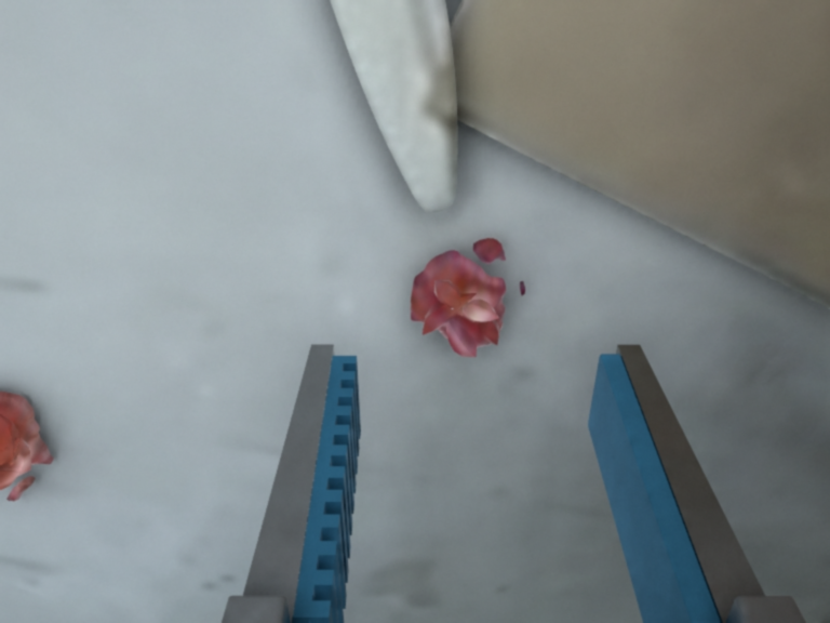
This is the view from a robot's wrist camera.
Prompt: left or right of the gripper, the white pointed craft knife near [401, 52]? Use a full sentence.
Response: With respect to the fingers, the white pointed craft knife near [401, 52] is located on the left.

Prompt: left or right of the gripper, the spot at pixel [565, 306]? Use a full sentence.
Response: With respect to the fingers, the spot at pixel [565, 306] is located on the right.

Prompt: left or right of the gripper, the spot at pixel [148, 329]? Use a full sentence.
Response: With respect to the fingers, the spot at pixel [148, 329] is located on the left.

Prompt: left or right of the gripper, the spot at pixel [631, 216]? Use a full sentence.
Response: With respect to the fingers, the spot at pixel [631, 216] is located on the right.

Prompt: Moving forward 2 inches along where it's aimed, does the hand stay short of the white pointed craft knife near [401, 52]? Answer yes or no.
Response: No.

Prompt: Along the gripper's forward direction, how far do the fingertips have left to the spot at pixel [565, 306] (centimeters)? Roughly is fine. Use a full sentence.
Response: The approach depth from the fingertips to the spot at pixel [565, 306] is about 3 centimeters.

